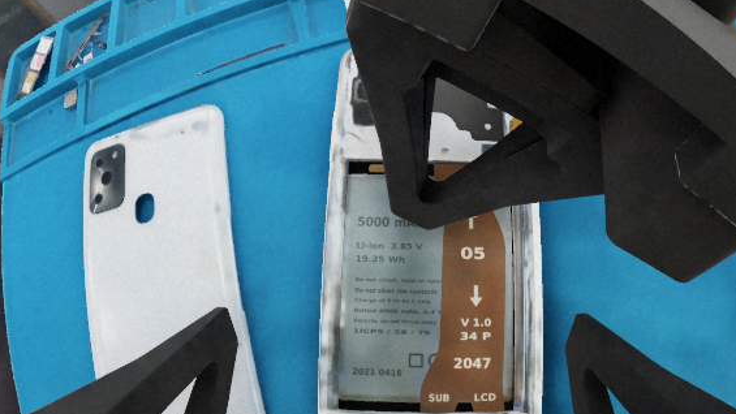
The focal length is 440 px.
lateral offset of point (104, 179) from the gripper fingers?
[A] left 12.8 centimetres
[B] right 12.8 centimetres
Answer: A
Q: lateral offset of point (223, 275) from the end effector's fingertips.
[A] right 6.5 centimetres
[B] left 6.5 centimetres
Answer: B
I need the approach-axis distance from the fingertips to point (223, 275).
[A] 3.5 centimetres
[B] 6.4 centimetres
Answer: A
